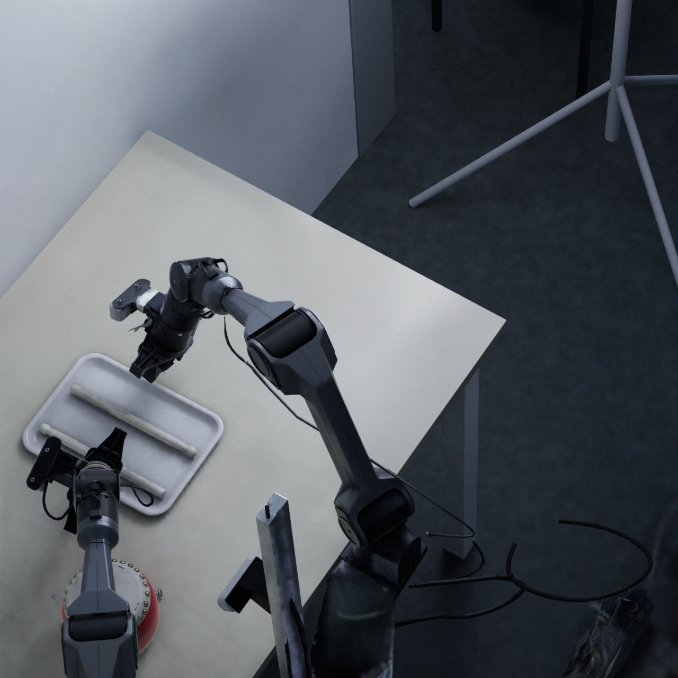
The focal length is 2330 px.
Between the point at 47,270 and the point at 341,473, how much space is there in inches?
28.40

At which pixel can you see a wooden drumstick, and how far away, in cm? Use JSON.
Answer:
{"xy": [82, 394], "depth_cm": 354.9}

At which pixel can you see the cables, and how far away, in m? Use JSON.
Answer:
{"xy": [409, 621], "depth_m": 3.346}

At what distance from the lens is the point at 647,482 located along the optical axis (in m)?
4.292

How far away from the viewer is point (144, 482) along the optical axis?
346.5 centimetres

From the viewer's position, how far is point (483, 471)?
14.169ft

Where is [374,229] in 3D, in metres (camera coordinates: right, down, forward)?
(0.070, -0.216, 4.609)

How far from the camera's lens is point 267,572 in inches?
109.43

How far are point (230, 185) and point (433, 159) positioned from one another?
1005 millimetres

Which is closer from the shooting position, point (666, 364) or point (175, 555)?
point (175, 555)

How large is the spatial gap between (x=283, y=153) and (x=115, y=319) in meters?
1.004

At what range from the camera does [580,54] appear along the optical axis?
461.3cm

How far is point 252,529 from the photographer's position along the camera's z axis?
3438mm

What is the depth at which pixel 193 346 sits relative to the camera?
3.607 m

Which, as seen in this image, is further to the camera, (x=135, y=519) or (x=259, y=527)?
(x=135, y=519)

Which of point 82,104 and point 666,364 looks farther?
point 666,364

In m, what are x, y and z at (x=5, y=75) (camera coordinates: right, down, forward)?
(-0.479, -0.379, 3.353)

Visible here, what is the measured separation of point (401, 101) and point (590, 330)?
66.1 cm

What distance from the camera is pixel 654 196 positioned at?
4.309 metres
